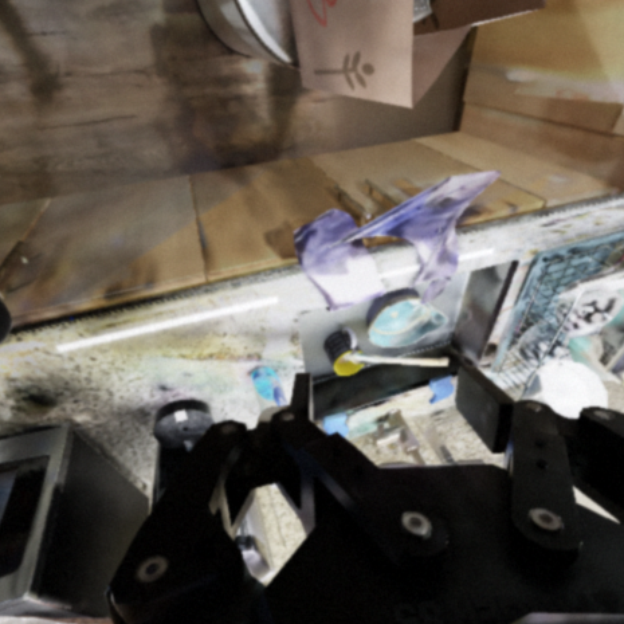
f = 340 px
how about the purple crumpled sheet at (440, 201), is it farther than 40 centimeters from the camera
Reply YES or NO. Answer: YES
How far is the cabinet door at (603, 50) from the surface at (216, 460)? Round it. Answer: about 120 centimeters
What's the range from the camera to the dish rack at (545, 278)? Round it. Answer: about 80 centimeters
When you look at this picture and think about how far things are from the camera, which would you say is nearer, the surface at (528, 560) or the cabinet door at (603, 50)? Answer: the surface at (528, 560)
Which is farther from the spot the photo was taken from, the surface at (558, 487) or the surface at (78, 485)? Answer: the surface at (78, 485)
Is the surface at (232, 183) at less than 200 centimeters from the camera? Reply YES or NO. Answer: YES
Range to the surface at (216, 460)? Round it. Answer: about 9 centimeters
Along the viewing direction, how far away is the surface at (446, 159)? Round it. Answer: about 112 centimeters
